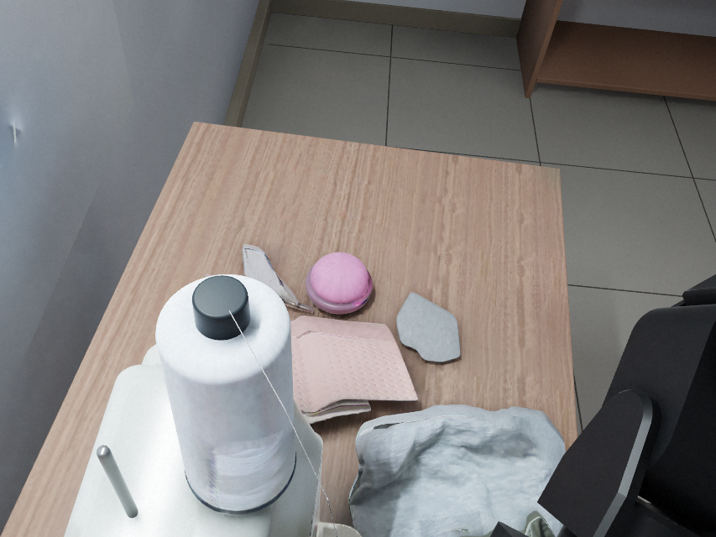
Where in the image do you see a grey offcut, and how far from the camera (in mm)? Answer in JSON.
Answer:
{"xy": [423, 336], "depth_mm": 674}

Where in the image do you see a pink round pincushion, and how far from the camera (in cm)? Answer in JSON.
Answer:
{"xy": [347, 292], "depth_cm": 67.4}

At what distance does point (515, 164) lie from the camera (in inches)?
34.11

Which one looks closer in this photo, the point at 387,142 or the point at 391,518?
the point at 391,518

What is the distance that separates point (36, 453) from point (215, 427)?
29.25 inches

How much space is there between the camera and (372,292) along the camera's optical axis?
0.720 m

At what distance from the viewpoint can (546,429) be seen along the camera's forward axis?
2.051 ft

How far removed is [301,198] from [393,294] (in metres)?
0.169

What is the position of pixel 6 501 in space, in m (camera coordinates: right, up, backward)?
(-0.410, -0.271, -0.796)

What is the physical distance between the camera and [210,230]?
755 millimetres

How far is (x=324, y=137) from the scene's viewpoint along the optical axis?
199.6cm

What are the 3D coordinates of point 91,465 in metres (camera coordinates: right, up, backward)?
(-0.121, -0.089, -0.310)

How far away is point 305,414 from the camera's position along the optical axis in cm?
59.0

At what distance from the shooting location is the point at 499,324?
2.320ft

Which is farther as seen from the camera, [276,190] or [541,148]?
[541,148]

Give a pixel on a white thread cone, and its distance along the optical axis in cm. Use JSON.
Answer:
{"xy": [251, 420], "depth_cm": 24.2}

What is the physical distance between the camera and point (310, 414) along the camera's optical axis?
0.589 metres

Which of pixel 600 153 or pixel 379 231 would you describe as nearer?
pixel 379 231

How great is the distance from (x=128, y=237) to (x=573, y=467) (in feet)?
3.102

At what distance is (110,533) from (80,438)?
1.092 feet
